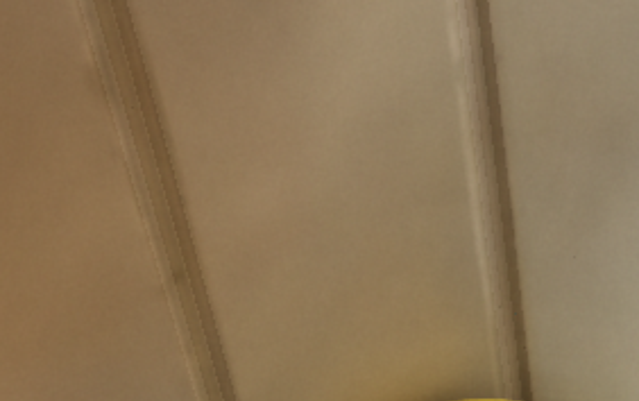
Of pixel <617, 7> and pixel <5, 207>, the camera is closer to pixel <5, 207>.
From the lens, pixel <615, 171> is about 28.3 cm away.
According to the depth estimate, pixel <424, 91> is 24.2 cm from the camera.
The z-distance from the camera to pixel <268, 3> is 21.5 cm.
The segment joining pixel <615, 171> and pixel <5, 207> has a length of 19.8 cm.
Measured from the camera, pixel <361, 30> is 22.9 cm away.
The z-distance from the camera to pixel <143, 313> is 22.2 cm.
